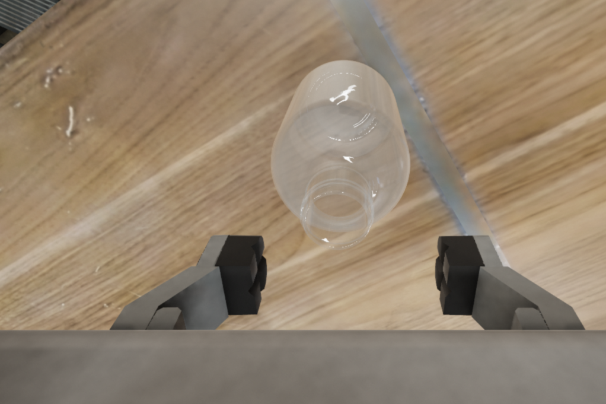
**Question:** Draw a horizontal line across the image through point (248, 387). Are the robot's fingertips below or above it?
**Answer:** Above

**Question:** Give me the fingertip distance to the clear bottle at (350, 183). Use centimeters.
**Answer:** ~2.9 cm

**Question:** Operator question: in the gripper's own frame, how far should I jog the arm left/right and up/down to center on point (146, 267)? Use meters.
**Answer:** 0.159 m left; 0.131 m down

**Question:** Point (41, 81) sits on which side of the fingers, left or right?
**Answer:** Left

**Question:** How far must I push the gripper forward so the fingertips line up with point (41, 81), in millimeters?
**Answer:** ~159 mm

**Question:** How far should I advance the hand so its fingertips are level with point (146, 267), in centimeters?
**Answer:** ~15.7 cm

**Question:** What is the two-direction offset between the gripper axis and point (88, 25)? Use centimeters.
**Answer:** 15.3 cm left; 4.3 cm up

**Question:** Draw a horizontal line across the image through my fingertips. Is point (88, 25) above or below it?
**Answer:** Above

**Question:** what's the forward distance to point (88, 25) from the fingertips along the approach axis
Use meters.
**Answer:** ~0.160 m

